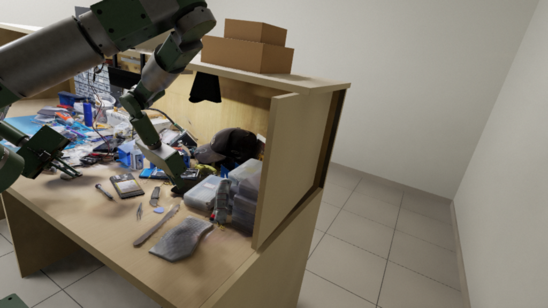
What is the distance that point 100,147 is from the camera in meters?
1.146

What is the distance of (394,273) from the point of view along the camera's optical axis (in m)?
1.855

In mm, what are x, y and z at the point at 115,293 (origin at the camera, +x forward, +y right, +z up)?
(1427, -824, -724)

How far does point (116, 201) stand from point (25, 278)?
1.089 m

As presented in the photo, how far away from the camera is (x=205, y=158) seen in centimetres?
116.5

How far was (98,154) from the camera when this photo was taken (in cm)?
109.5

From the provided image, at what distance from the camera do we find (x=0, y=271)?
145.2 cm

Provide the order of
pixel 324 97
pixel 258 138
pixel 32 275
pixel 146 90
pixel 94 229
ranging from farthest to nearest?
pixel 32 275, pixel 258 138, pixel 324 97, pixel 94 229, pixel 146 90

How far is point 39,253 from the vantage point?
147.1 centimetres

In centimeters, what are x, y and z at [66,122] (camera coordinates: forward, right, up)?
(140.3, -105.8, 16.3)

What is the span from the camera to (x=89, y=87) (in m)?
1.665

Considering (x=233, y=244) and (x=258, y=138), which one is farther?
(x=258, y=138)

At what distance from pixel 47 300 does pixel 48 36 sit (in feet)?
5.081

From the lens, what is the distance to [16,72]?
0.347 m

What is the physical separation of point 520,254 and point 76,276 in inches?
87.18

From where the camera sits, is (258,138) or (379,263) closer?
(258,138)

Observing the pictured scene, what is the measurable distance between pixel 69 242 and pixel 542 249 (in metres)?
2.318
